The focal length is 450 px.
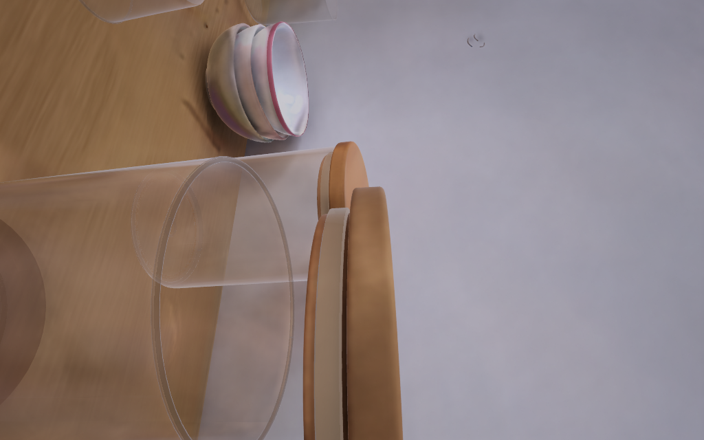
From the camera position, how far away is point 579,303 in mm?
368

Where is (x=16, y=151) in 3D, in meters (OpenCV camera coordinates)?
(-0.176, -0.036, 0.236)

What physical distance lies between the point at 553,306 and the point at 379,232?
31.8 cm

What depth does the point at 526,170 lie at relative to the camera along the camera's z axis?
17.15 inches

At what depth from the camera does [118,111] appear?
31.6 cm

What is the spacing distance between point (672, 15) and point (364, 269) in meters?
0.570

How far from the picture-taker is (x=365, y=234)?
0.104 m

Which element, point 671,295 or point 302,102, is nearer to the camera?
point 671,295

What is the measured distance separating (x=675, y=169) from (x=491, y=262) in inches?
7.38

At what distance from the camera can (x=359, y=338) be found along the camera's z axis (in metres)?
0.090

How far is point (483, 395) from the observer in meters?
0.351

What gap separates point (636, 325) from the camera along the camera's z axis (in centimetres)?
35.2

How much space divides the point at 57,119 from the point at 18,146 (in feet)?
0.110

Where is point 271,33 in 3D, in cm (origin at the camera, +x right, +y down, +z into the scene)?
(-7.1, -16.6, 40.1)

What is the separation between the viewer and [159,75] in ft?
1.207

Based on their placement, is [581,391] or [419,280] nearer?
[581,391]

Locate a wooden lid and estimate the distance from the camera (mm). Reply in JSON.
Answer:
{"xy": [363, 285], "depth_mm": 95}

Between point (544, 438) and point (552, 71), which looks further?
point (552, 71)
